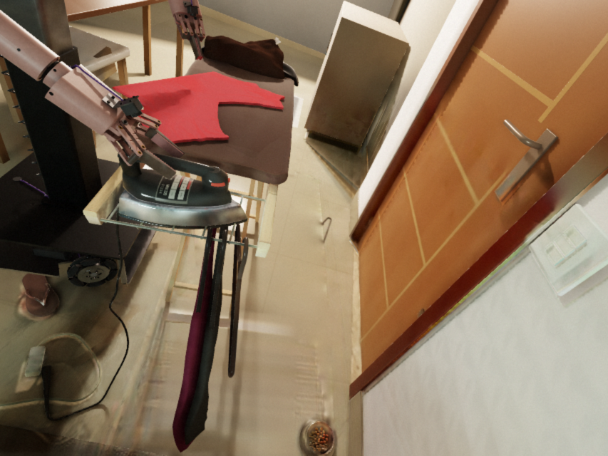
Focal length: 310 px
Question: distance the dark clothes hanger at x=236, y=303 and the brown garment at x=264, y=53
Report lengths in m.
Answer: 1.02 m

Question: Estimate the distance from the camera to pixel x=1, y=218. Report lengths in m.
Answer: 1.18 m

Question: The red shirt at x=197, y=98 nearer to the lens than the brown sandal at x=39, y=305? (yes/no)
Answer: yes

Question: Which is the more faraway one, the dark clothes hanger at x=236, y=303 or the brown garment at x=264, y=53?
Answer: the brown garment

Question: The black iron cord at x=45, y=375 and pixel x=288, y=192: which one is nearer to the camera?
Answer: the black iron cord at x=45, y=375

Question: Quick sanity check: pixel x=517, y=266 more than 1 m out from the camera? (yes/no)
Answer: no

Question: As seen in the photo, which lies farther from the camera: pixel x=244, y=182 or pixel x=316, y=378?
Answer: pixel x=244, y=182

